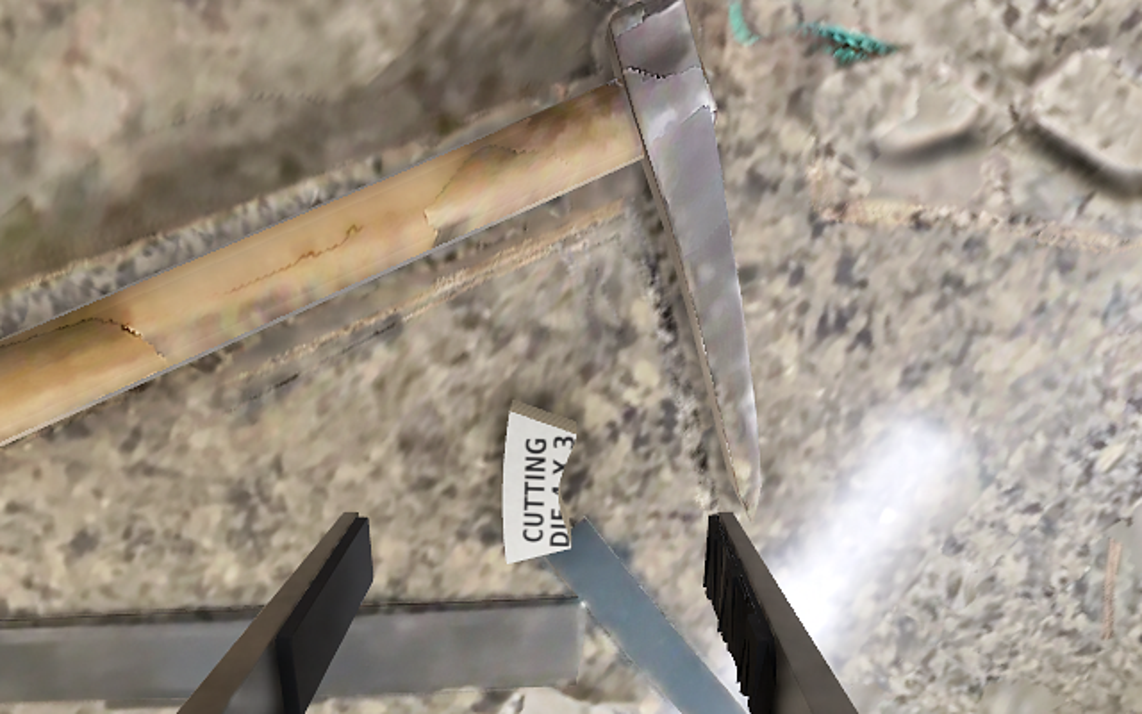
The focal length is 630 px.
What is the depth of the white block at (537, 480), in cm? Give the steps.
True size ≈ 5.0 cm
Opposite edges: (534, 556), (541, 408)
Size in pixels = √((541 − 534)² + (556 − 408)²) = 148 px
Depth = focal length × true size / size in pixels = 630 × 5.0 / 148 = 21.3 cm
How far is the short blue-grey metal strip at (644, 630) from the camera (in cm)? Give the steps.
True size ≈ 2.0 cm
Opposite edges: (623, 649), (663, 615)
Size in pixels = √((663 − 623)² + (649 − 615)²) = 52 px
Depth = focal length × true size / size in pixels = 630 × 2.0 / 52 = 24.2 cm
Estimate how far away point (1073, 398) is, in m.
0.21
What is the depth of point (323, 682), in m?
0.24
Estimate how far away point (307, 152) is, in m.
0.19
